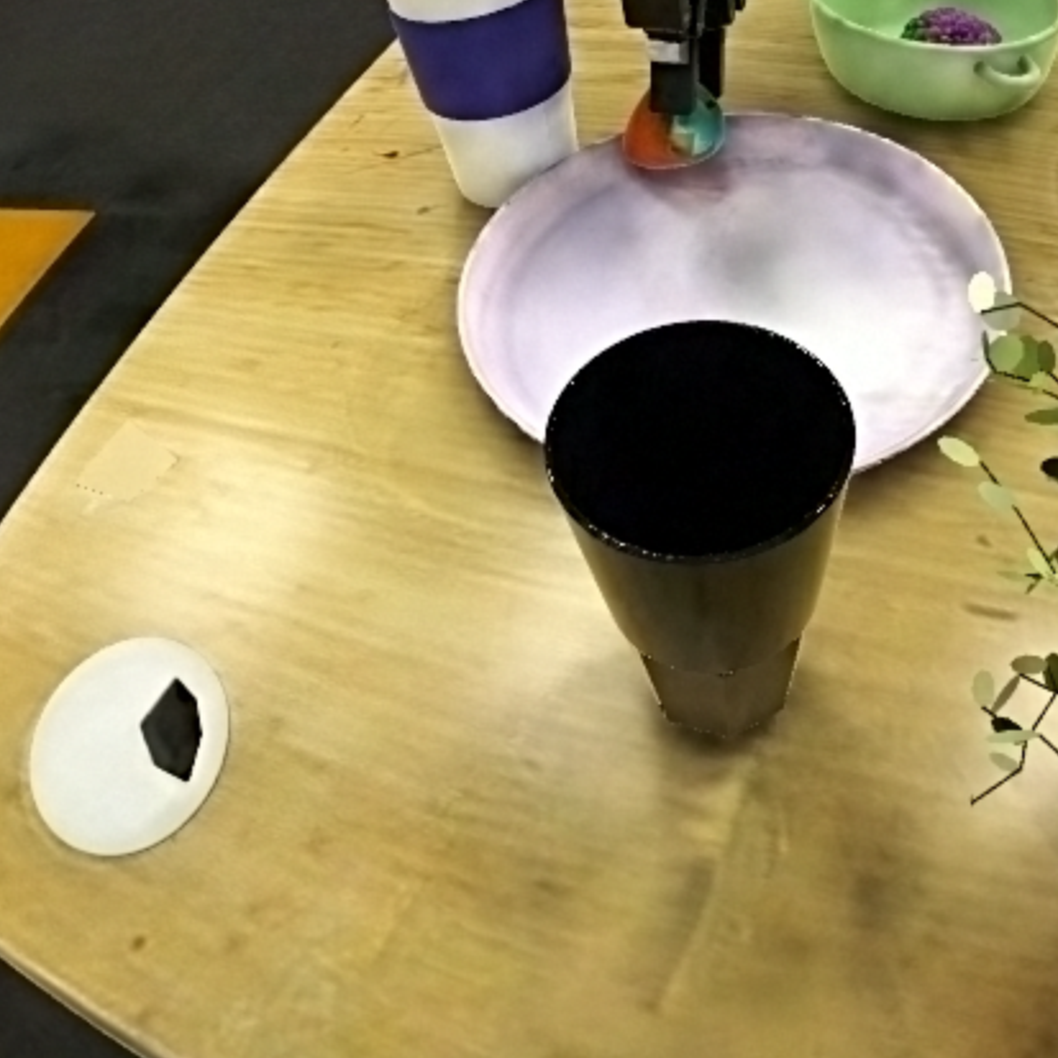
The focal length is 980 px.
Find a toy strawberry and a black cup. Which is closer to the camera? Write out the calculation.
Toy strawberry: at (675, 137), depth ≈ 45.1 cm
Black cup: at (726, 490), depth ≈ 29.1 cm
Compare the depths: 29.1 < 45.1
Answer: black cup
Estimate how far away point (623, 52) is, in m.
0.591
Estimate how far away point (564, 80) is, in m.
0.461
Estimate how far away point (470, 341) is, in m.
0.418
